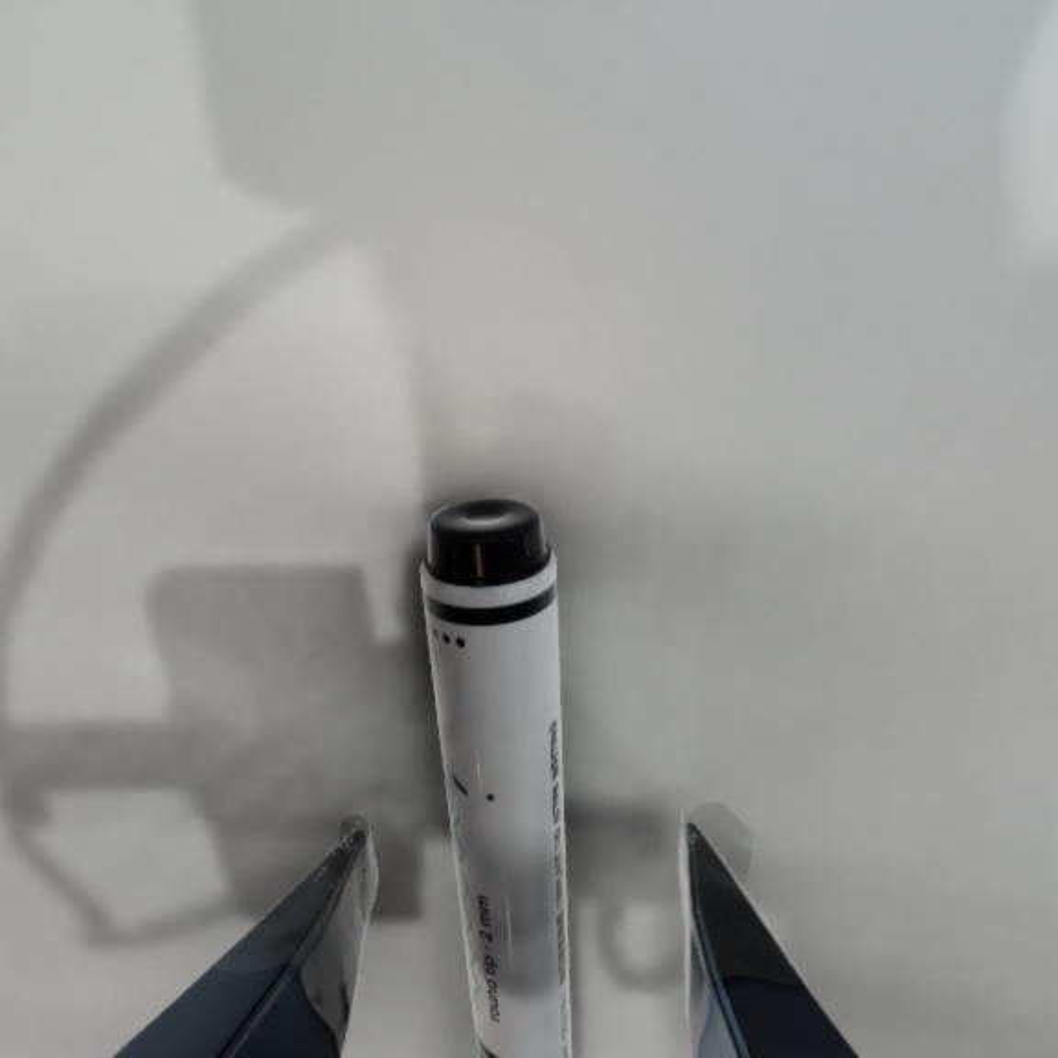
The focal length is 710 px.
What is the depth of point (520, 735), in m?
0.082
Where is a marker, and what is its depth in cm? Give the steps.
Location: (500, 851)
Edges: (444, 779), (561, 775)
Apparent size = √((561 − 444)² + (779 − 775)²) = 117 px
Real size ≈ 1.5 cm
Depth = focal length × real size / apparent size = 710 × 1.5 / 117 = 9.1 cm
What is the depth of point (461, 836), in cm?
9.0
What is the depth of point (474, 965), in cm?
9.9
